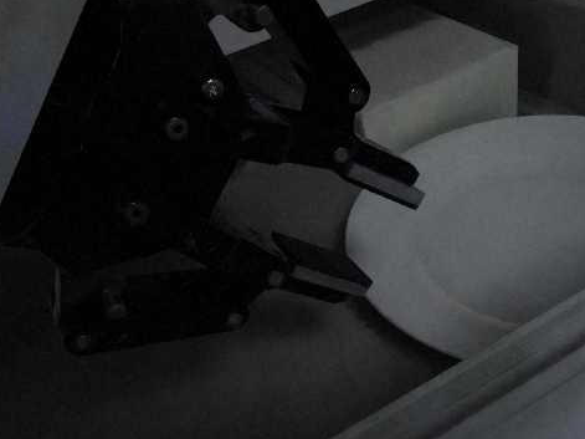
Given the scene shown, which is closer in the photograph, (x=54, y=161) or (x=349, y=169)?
(x=54, y=161)

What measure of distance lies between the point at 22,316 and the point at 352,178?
21.6 centimetres

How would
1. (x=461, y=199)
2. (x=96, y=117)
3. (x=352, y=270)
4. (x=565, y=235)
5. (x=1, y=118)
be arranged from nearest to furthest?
(x=1, y=118) → (x=96, y=117) → (x=352, y=270) → (x=565, y=235) → (x=461, y=199)

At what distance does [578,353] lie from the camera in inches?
4.38

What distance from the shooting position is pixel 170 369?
0.320 meters

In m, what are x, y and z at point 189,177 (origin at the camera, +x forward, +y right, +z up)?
(0.208, -0.030, 0.012)

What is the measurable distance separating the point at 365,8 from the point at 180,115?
330 millimetres

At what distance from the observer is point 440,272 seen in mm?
329

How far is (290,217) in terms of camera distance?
0.397 meters

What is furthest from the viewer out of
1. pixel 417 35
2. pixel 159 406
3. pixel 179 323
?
pixel 417 35

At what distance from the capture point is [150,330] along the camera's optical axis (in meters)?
0.225

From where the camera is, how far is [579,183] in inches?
14.35

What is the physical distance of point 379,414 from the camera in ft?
0.379

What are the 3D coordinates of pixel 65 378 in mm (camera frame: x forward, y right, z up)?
(328, -103, -72)

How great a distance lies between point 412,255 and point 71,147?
0.204 m

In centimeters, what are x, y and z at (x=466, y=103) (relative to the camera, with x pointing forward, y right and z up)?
(40.7, 9.9, 6.6)

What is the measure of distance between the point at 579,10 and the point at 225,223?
0.270 meters

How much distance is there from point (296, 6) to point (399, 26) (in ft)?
0.895

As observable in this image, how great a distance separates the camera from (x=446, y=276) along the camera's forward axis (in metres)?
0.327

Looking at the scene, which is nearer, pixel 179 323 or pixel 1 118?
pixel 1 118

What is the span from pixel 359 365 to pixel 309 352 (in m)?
0.024

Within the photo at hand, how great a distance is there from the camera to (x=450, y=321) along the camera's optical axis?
0.289 meters
